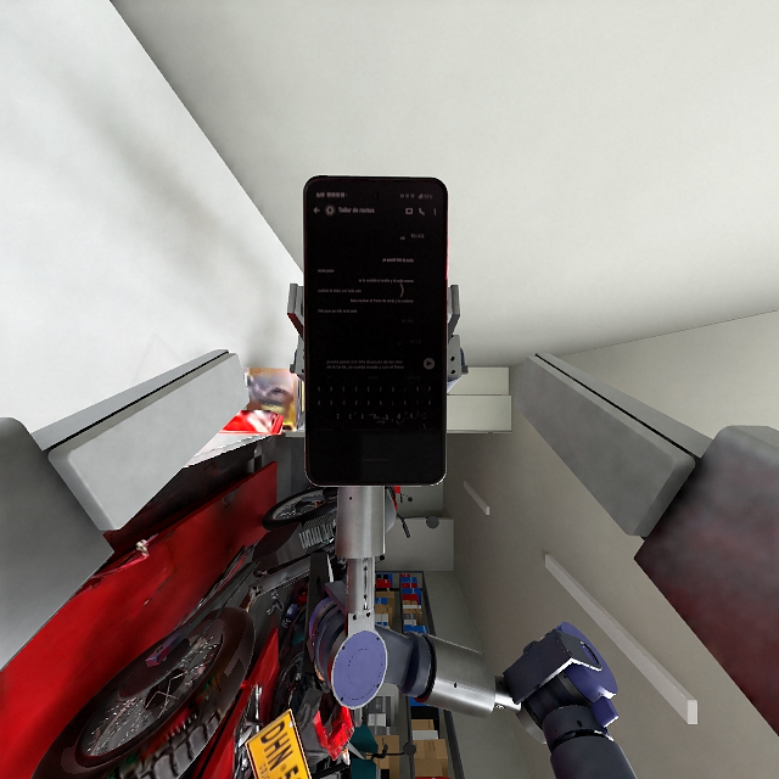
What is the current distance between the fingertips and the black smartphone located at (x=379, y=392)?
a: 3.4 cm b: 5.8 cm c: 10.1 cm
b
Is the point at (x=374, y=74) positioned to the left or right of the gripper in this frame?
a: right b: left
b
Camera-to-point at (x=374, y=74) range?
a: 41.5 cm b: 27.8 cm
b
